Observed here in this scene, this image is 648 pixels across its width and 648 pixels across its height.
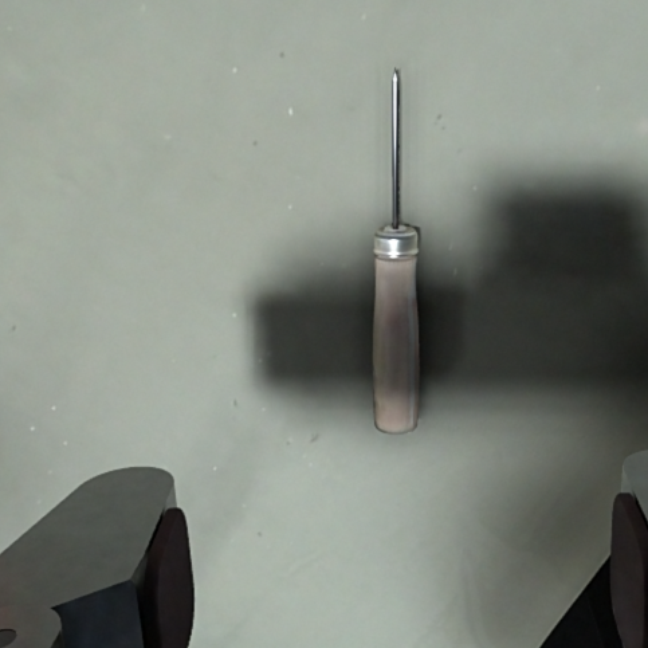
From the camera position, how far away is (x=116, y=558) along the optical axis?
0.474 ft

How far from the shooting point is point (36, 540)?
153 mm

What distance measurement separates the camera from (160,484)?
0.563ft

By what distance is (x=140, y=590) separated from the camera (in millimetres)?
141

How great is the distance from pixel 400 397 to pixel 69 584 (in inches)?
7.39

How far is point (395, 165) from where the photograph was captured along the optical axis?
28.5 cm

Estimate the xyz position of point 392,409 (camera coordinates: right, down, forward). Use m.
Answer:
(0.028, 0.034, 0.312)

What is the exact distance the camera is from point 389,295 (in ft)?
0.97

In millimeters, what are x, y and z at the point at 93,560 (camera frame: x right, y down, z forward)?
(-41, 42, 145)

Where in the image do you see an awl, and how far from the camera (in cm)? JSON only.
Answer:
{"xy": [392, 376], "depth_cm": 30.7}

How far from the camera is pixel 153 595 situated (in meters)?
0.14

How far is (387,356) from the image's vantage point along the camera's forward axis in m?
0.30

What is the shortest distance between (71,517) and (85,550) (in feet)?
0.05

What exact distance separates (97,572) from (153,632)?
15 millimetres

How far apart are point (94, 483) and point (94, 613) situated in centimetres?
4.3
